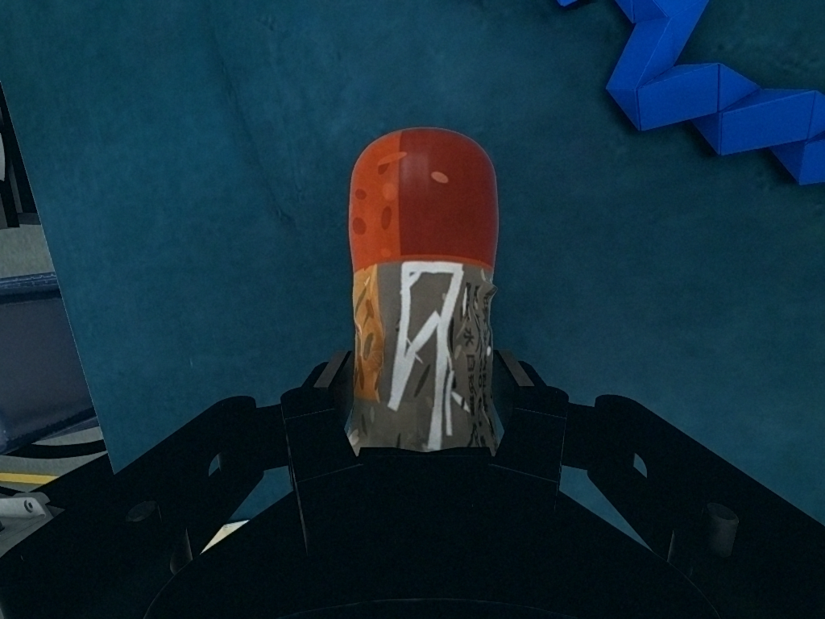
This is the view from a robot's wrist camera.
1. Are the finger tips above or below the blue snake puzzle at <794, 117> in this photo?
Below.
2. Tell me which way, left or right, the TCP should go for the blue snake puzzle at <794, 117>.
Right.
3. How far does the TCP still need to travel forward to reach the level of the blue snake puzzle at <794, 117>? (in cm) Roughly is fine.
5 cm.
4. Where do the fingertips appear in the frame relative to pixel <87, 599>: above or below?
Above.
